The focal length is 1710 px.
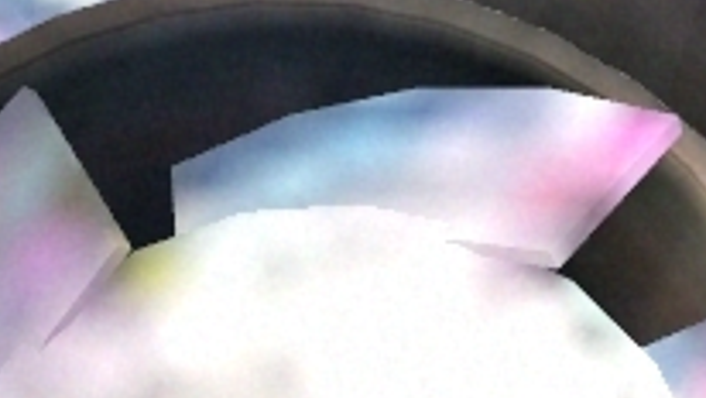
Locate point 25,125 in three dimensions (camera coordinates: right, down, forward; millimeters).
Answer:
(-14, -3, 74)

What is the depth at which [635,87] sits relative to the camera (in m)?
0.091

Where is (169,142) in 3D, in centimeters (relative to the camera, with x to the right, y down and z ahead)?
(-1.1, -0.3, 10.5)

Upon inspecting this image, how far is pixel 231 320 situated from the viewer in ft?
0.238

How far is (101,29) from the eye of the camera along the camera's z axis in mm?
93

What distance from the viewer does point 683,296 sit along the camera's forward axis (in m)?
0.097

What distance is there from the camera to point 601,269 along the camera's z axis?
0.105 metres

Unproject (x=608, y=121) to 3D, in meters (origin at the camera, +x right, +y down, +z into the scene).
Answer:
(0.011, -0.003, 0.075)

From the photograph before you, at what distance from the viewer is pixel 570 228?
0.071 metres

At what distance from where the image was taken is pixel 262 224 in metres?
0.075

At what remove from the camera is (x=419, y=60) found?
97mm

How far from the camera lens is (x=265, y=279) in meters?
0.074
